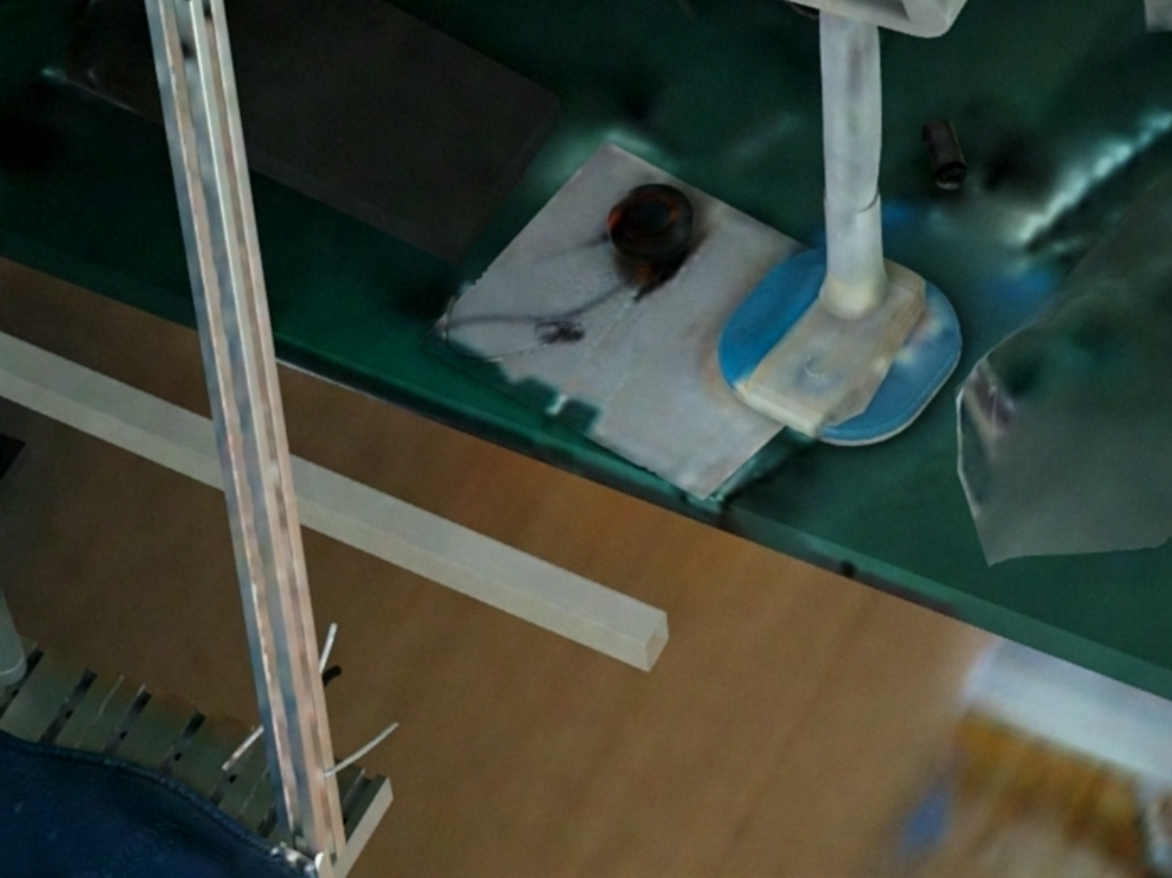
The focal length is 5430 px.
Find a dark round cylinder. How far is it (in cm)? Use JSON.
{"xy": [642, 223], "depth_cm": 366.3}
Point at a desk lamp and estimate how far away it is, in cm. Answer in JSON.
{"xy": [808, 347], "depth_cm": 358.2}
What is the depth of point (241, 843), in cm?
338.2
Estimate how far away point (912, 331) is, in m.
3.587
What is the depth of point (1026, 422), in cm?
349.9
